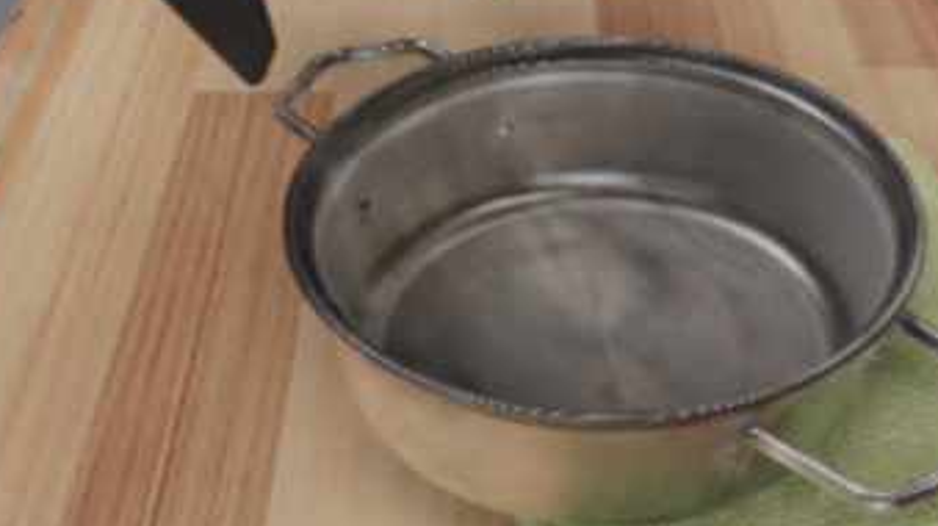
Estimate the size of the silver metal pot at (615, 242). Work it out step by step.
Real span ≈ 9.1 cm
Edges: (299, 287), (920, 276)
Span in the image = √((920 − 299)² + (287 − 276)²) = 621 px
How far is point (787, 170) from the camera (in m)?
0.234
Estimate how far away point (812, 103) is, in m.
0.226
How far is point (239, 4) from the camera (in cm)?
20.4
